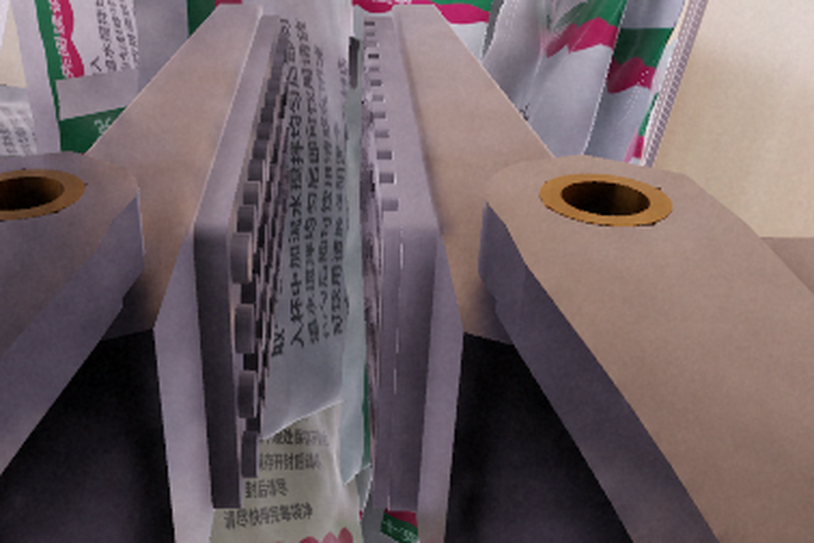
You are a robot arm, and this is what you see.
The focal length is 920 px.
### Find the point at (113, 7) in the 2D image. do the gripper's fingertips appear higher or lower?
Lower

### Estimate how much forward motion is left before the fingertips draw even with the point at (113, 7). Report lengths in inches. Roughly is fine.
Around 3 inches

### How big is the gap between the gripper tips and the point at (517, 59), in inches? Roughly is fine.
Around 1 inch

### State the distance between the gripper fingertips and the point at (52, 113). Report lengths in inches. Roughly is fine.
Around 3 inches

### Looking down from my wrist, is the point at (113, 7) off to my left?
Yes

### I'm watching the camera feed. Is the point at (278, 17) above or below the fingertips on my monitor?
Above

